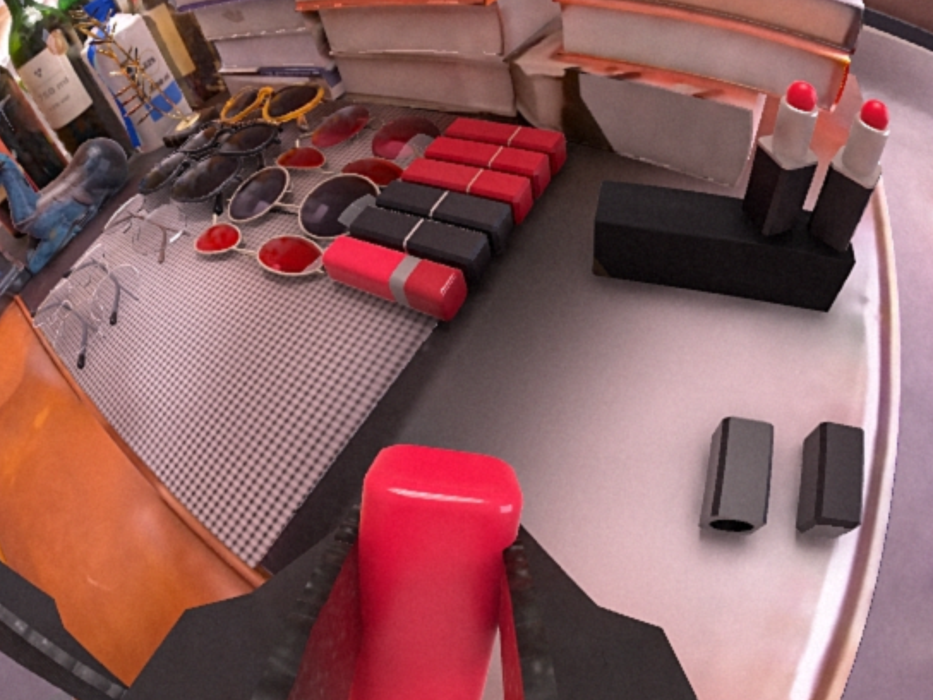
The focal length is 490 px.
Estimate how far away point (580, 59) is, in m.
0.267
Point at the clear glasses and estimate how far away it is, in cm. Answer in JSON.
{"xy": [86, 326], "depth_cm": 27.5}
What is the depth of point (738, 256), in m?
0.190
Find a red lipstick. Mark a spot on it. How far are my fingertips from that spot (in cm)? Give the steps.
Where the fingertips would meet: at (435, 532), depth ≈ 7.1 cm
Red lipstick: at (410, 283), depth ≈ 22.3 cm
Ahead = object depth - fingertip depth = 22.3 - 7.1 = 15.2 cm
Right of the fingertips ≈ -2.0 cm
Down from the fingertips ≈ -4.5 cm
Distance = sqrt(ahead^2 + right^2 + down^2) = sqrt(15.2^2 + (-2.0)^2 + (-4.5)^2) = 16.0 cm
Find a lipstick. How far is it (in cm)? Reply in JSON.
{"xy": [784, 186], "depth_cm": 15.7}
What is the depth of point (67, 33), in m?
0.337
